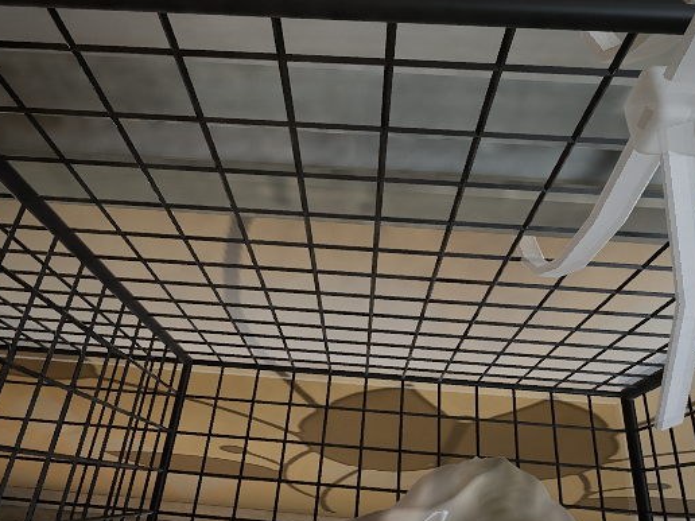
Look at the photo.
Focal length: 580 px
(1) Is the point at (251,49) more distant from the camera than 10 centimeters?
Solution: No
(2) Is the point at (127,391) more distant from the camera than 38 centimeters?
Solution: No
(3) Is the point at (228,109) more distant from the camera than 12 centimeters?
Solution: No
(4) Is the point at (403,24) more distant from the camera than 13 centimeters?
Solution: No
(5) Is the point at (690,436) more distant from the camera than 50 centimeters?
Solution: No
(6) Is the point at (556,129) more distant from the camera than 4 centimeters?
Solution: Yes
